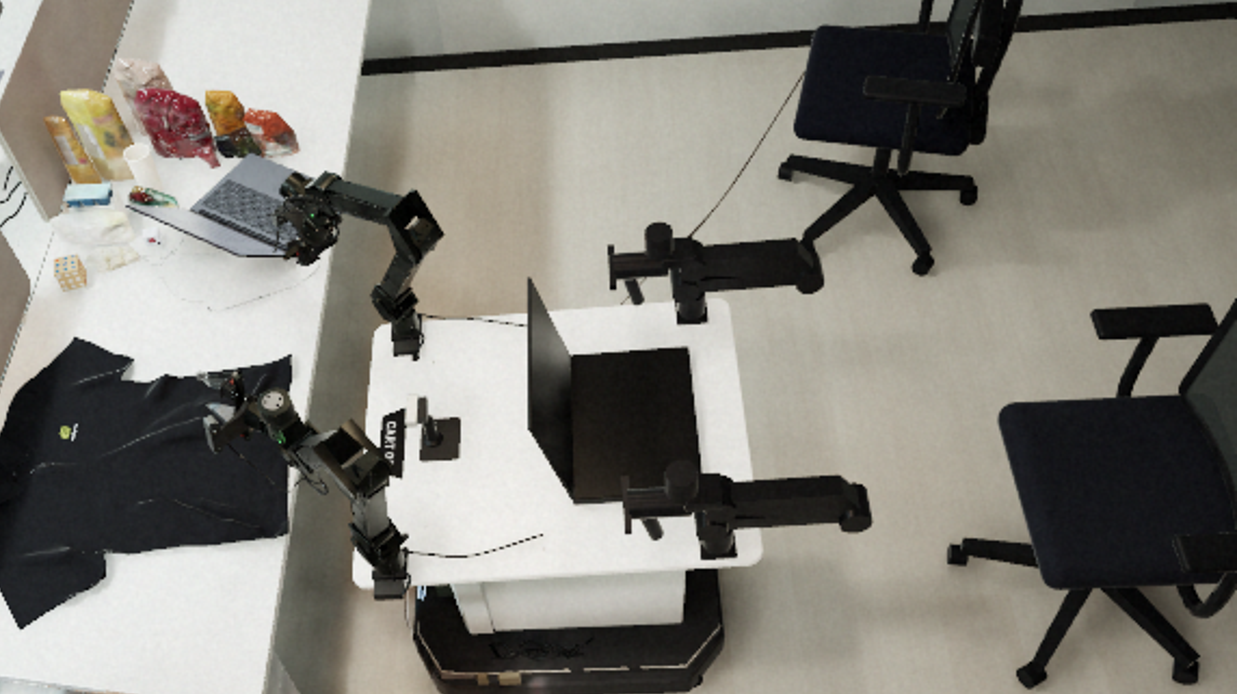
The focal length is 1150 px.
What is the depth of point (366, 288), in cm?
371.5
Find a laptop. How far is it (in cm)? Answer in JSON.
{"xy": [600, 433], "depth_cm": 234.9}
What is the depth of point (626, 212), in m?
3.825
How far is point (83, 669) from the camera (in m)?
2.167
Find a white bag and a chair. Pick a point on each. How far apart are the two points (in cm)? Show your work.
White bag: at (111, 228), depth ~ 277.0 cm
Chair: at (905, 89), depth ~ 302.2 cm
Difference in the image plane ~ 204.4 cm
Depth difference = 302.2 - 277.0 = 25.2 cm
Total distance = sqrt(difference in the image plane**2 + depth difference**2) = sqrt(204.4**2 + 25.2**2) = 205.9 cm
